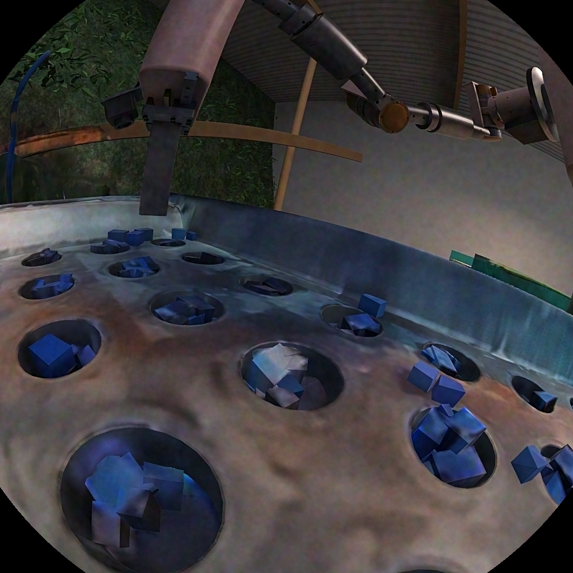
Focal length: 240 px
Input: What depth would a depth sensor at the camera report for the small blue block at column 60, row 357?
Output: 2.1 inches.
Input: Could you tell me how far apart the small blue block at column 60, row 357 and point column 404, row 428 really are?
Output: 4.3 inches.
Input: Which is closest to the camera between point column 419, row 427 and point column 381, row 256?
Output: Point column 419, row 427.
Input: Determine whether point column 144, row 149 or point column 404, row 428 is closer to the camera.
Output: Point column 404, row 428.
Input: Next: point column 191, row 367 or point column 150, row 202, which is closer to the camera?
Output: Point column 191, row 367.
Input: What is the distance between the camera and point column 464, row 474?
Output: 1.5 inches.
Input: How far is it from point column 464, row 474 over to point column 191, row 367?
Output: 3.4 inches.
